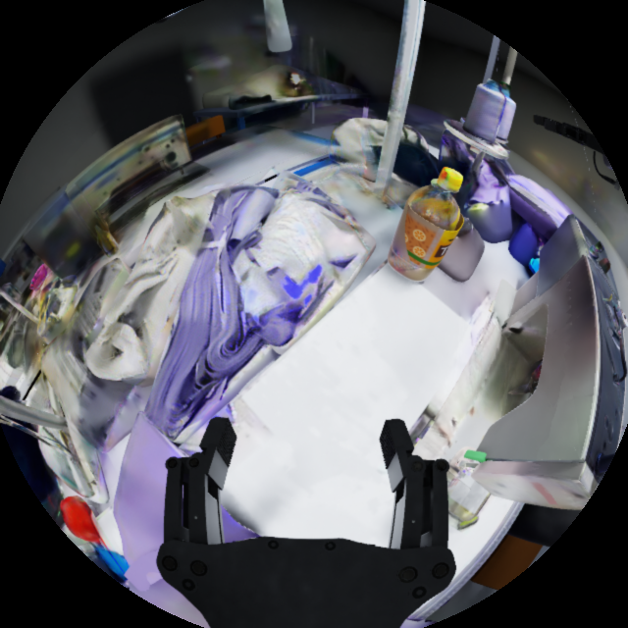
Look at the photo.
The grey sewing machine at x=569, y=313 has a depth from the camera of 14.9 centimeters.
The point at x=486, y=324 has a depth from the camera of 34.1 centimeters.
The tea bottle at x=429, y=206 has a depth from the camera of 26.9 centimeters.
The lilac thread cone at x=484, y=126 has a depth from the camera of 20.3 centimeters.
